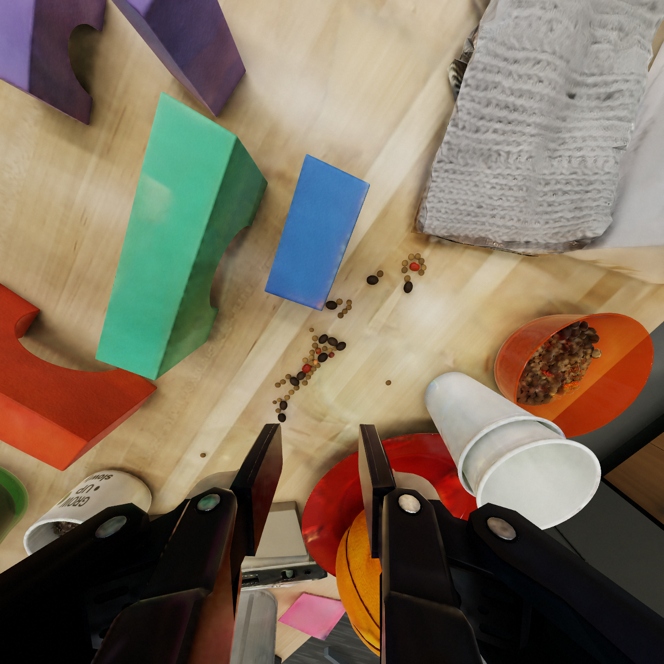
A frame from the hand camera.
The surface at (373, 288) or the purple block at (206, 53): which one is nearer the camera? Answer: purple block at (206, 53)
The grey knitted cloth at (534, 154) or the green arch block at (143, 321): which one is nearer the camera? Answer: green arch block
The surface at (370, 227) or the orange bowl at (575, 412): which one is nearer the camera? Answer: surface at (370, 227)
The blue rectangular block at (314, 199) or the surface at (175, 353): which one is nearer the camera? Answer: blue rectangular block at (314, 199)
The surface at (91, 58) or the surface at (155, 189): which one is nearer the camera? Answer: surface at (155, 189)
